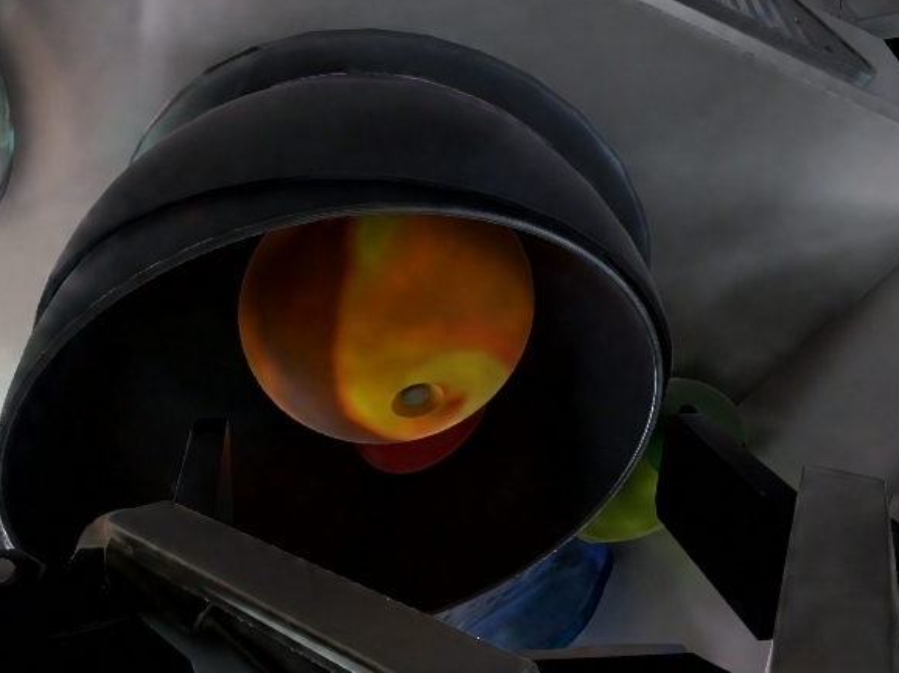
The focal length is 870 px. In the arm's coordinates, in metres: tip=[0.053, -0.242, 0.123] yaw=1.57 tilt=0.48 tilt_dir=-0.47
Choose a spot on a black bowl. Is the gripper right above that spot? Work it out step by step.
Black bowl: at (400, 126)
Where the gripper would land: (451, 309)
Gap right in the picture ~ -0.016 m
Gap up in the picture ~ 0.039 m
Picture right, in the arm's axes = (cos(yaw), sin(yaw)) = (cos(1.57), sin(1.57)) = (0.001, 1.000)
Picture up, in the arm's axes = (-sin(yaw), cos(yaw)) = (-1.000, 0.001)
Move = gap right * picture right + gap up * picture up = -0.016 * (0.001, 1.000) + 0.039 * (-1.000, 0.001) = (-0.039, -0.016) m
Goal = tip + move = (0.053, -0.242) + (-0.039, -0.016) = (0.014, -0.258) m
Distance to move = sqrt((-0.039)**2 + (-0.016)**2) = 0.042 m
Lined up (within 0.02 m)? 0.042 >= 0.02, so no
